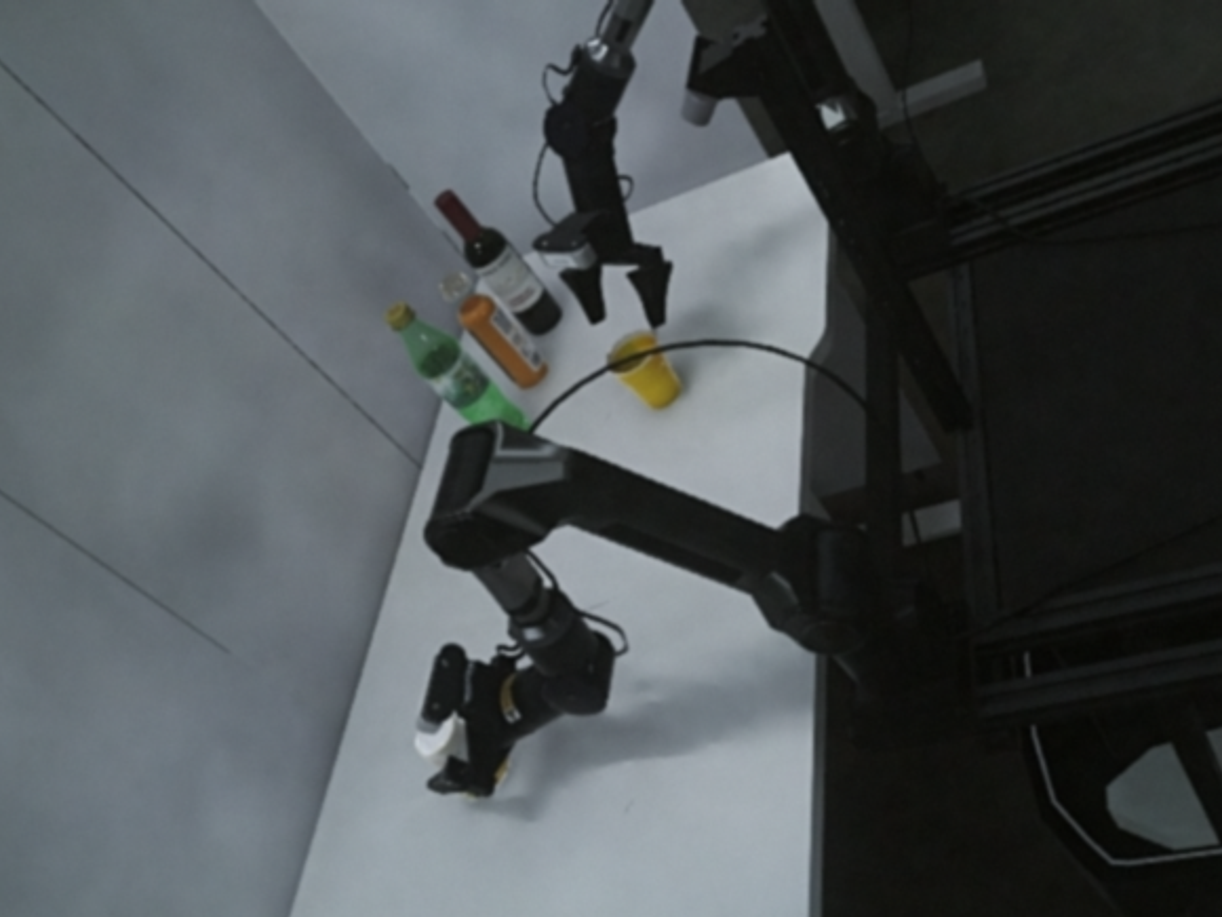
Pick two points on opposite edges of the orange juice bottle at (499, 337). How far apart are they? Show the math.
Physical size ≈ 18.5 cm
Edges: (445, 276), (539, 381)
Size in the image = sqrt((539 - 445)^2 + (381 - 276)^2) = 141 px
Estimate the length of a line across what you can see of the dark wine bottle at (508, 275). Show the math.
Physical size ≈ 22.0 cm
Edges: (451, 208), (553, 328)
Size in the image = sqrt((553 - 451)^2 + (328 - 208)^2) = 157 px
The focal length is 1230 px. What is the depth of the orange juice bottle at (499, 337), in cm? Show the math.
Depth = focal length * physical size / size in the image = 1230 * 18.5 / 141 = 161.4 cm
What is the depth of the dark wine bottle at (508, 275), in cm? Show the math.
Depth = focal length * physical size / size in the image = 1230 * 22.0 / 157 = 172.4 cm
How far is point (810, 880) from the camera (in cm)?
103.1
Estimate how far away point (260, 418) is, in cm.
143.0
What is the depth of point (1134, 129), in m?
1.384
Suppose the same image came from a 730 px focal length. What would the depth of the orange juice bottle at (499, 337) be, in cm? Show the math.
Depth = focal length * physical size / size in the image = 730 * 18.5 / 141 = 95.8 cm
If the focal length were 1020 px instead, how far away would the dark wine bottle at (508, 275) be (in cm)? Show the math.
Depth = focal length * physical size / size in the image = 1020 * 22.0 / 157 = 142.9 cm
